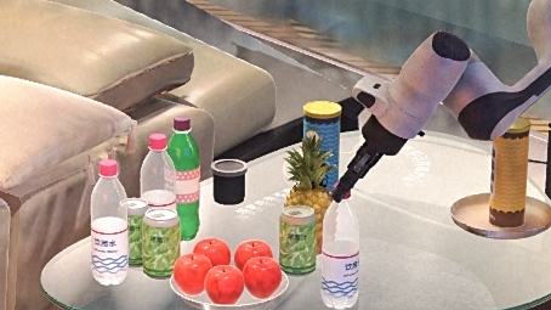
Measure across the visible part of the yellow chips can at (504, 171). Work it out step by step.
Physical span: about 6.7 cm
Edge pixels: (491, 171), (527, 173)
Span in the image = sqrt((527 - 491)^2 + (173 - 171)^2) = 36 px
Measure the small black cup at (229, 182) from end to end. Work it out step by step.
Physical span: about 9.1 cm
Edge pixels: (229, 159), (229, 205)
Span in the image = 205 - 159 = 46 px
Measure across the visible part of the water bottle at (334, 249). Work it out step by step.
Physical span: about 6.4 cm
Edge pixels: (321, 249), (359, 250)
Span in the image = sqrt((359 - 321)^2 + (250 - 249)^2) = 38 px
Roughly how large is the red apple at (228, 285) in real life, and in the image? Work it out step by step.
Physical span: about 7.0 cm
Edge pixels: (203, 285), (244, 285)
Span in the image = 244 - 203 = 41 px
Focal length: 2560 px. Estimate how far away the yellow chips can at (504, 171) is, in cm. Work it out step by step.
Depth = focal length * physical span / span in the image = 2560 * 6.7 / 36 = 476.4 cm
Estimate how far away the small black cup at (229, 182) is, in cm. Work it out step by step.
Depth = focal length * physical span / span in the image = 2560 * 9.1 / 46 = 506.4 cm
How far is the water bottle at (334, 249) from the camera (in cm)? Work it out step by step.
Depth = focal length * physical span / span in the image = 2560 * 6.4 / 38 = 431.2 cm
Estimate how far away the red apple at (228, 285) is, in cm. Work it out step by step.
Depth = focal length * physical span / span in the image = 2560 * 7.0 / 41 = 437.1 cm
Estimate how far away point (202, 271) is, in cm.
441.2
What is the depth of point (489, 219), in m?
4.774
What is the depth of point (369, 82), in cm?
427.0
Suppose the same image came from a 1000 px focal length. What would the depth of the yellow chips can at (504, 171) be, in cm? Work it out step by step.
Depth = focal length * physical span / span in the image = 1000 * 6.7 / 36 = 186.1 cm
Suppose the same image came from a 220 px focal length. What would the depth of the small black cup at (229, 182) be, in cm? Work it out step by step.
Depth = focal length * physical span / span in the image = 220 * 9.1 / 46 = 43.5 cm
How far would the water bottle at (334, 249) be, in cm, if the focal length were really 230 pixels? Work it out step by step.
Depth = focal length * physical span / span in the image = 230 * 6.4 / 38 = 38.7 cm
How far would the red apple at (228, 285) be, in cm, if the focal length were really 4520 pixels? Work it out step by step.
Depth = focal length * physical span / span in the image = 4520 * 7.0 / 41 = 771.7 cm
